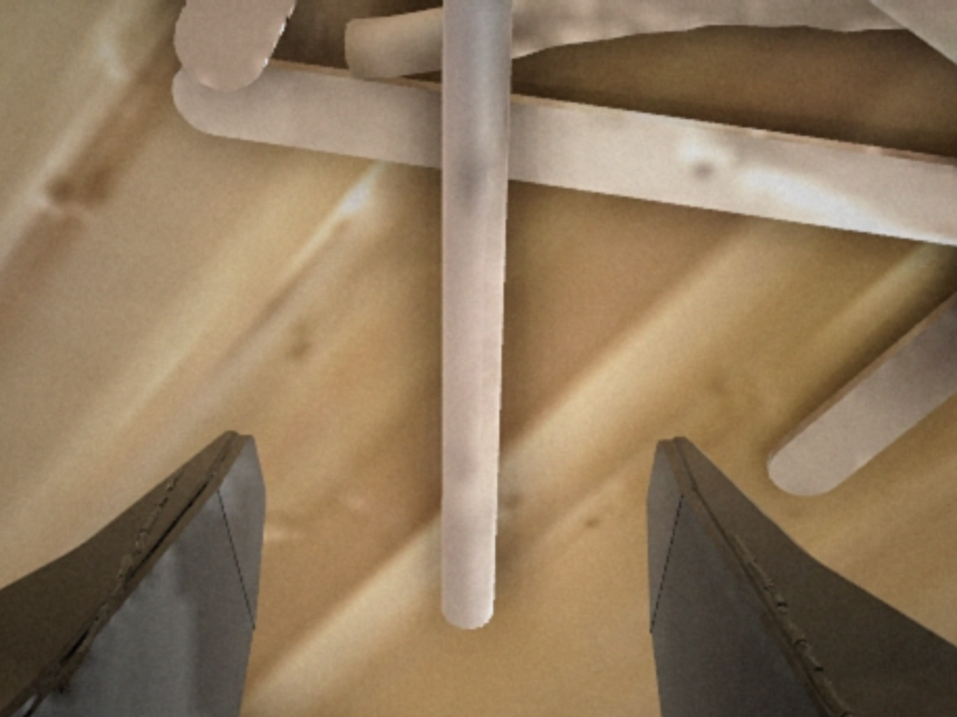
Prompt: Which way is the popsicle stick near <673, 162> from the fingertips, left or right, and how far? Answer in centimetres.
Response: Measured sideways from the fingers, the position of the popsicle stick near <673, 162> is 2.3 cm to the right.

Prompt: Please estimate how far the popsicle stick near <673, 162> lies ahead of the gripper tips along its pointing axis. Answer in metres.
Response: Counting only the direction the gripper points, the popsicle stick near <673, 162> is ahead of the jaw tips by 0.036 m.

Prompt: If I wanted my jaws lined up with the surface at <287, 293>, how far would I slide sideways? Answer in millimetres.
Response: Lining my fingers up with the surface at <287, 293> takes a sideways move of 22 mm to the left.

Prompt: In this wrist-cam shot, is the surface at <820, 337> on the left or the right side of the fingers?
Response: Relative to the gripper, the surface at <820, 337> is on the right.

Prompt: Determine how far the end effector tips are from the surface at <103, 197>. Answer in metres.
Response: Straight-line range from the fingertips to the surface at <103, 197>: 0.062 m.

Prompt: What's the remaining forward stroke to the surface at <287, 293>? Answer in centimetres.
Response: The along-axis distance from the fingertips to the surface at <287, 293> works out to 3.8 cm.

